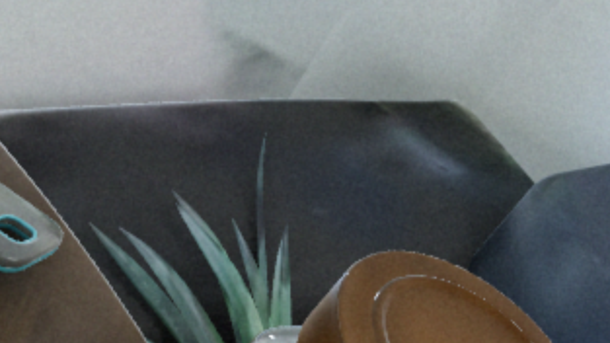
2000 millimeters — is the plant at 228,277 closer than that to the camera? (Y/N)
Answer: Y
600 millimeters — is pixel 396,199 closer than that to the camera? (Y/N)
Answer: N
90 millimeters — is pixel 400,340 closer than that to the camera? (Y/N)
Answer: N
